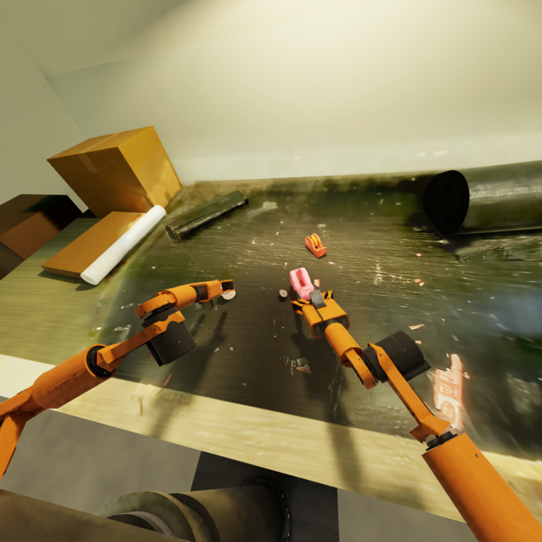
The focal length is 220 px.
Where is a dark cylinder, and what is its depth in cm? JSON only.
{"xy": [453, 213], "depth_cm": 73.8}
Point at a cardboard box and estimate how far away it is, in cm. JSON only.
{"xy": [134, 158], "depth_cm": 106.4}
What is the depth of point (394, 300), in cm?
66.0
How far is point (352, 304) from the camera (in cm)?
67.2
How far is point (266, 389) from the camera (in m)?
0.548
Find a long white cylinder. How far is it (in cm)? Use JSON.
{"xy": [139, 231], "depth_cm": 104.9}
